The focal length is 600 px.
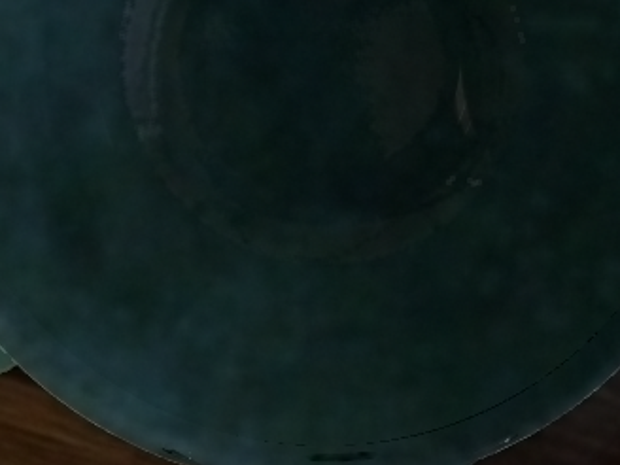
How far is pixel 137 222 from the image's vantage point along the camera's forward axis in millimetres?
73

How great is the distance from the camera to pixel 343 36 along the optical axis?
0.254 feet

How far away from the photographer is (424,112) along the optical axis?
0.081 metres

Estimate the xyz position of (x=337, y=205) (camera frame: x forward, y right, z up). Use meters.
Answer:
(0.083, 0.004, 0.004)

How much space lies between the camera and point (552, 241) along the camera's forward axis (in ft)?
0.234

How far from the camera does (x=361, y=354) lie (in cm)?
7.3

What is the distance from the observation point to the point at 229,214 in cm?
8.1

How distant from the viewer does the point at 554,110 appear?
0.073m

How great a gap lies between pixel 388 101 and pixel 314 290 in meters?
0.028

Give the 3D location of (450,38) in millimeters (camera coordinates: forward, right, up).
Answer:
(78, 19, 27)

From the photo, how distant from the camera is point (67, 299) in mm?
59

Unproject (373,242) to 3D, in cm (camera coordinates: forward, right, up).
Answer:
(8.2, 0.9, -0.1)

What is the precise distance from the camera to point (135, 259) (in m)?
0.071

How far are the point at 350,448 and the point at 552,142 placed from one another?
4.6 cm
